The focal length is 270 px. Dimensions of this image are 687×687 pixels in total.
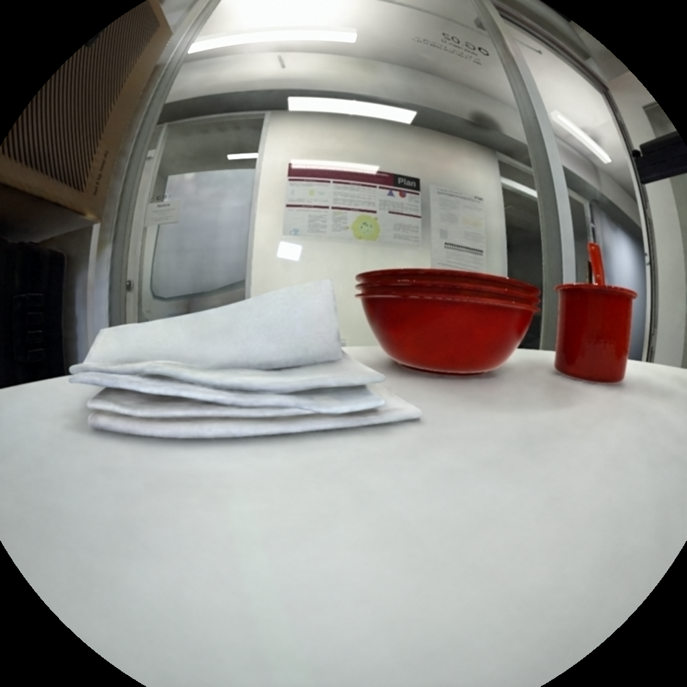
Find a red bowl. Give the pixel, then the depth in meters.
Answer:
(447, 328), 0.163 meters

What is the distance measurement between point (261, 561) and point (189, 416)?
61mm

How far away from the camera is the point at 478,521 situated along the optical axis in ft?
0.158

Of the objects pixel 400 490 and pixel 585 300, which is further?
pixel 585 300

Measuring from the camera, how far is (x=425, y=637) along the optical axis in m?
0.022

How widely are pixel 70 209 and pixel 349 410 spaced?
48.3 cm

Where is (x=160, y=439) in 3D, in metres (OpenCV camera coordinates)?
(-0.065, 0.034, 0.077)

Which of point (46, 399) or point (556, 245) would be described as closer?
point (46, 399)

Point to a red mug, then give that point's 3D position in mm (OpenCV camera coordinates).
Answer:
(592, 351), at (205, 6, 158)

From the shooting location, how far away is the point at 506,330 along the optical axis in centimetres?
15.9

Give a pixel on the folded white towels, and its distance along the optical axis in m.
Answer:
(307, 332), 0.135 m

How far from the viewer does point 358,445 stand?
0.089 meters

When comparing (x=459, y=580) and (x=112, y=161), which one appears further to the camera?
(x=112, y=161)

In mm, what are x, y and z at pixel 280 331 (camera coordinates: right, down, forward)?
(-31, -6, 131)

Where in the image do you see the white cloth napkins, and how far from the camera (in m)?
(175, 414), 0.080 m

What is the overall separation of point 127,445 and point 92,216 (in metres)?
0.468

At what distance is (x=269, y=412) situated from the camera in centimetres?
9.2

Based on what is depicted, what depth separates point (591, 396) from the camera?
129mm

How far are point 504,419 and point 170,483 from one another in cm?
13.1

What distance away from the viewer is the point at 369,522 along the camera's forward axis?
0.169 feet

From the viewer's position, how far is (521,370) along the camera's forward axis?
21.7 centimetres
